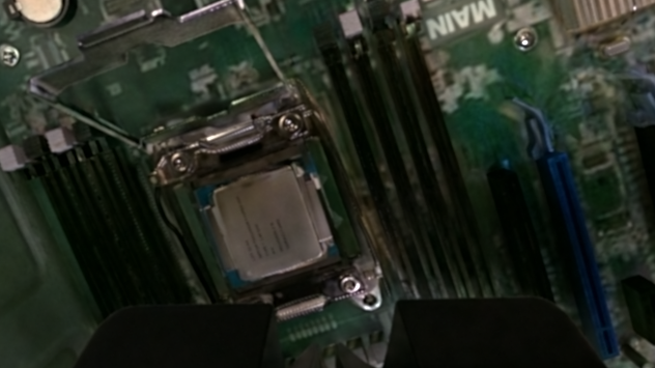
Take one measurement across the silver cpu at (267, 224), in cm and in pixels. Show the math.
True span ≈ 4.4 cm
Edges: (250, 171), (283, 271)
Apparent span = √((283 − 250)² + (271 − 171)²) = 105 px
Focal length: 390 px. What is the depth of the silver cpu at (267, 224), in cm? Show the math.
Depth = focal length × true span ÷ apparent span = 390 × 4.4 ÷ 105 = 16.3 cm
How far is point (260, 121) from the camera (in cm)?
15.9
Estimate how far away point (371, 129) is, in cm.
16.0
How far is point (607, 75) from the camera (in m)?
0.156
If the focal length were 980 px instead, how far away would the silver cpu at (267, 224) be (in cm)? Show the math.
Depth = focal length × true span ÷ apparent span = 980 × 4.4 ÷ 105 = 41.1 cm
